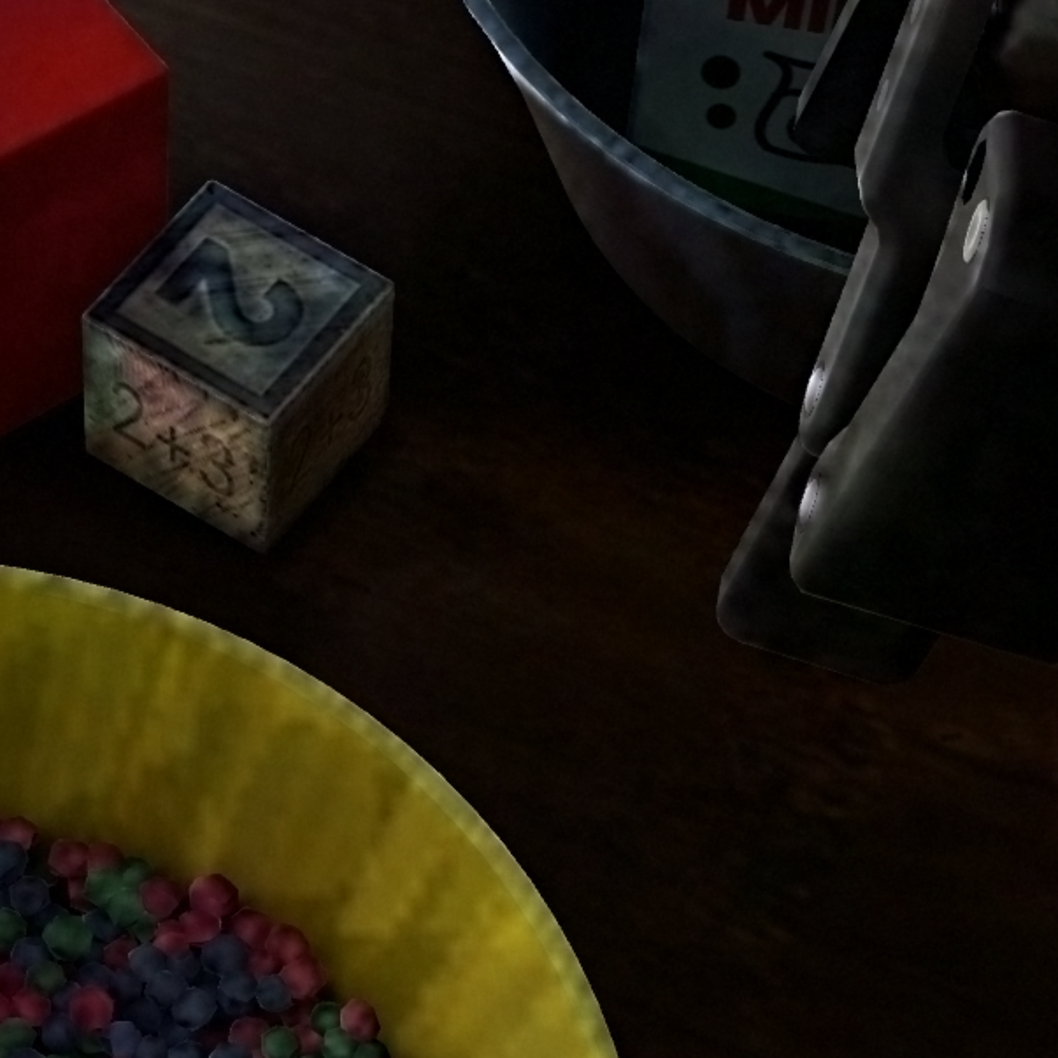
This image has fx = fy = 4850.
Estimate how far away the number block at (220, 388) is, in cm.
66.3
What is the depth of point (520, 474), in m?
0.662
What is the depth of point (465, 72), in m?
0.703
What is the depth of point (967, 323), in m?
0.401
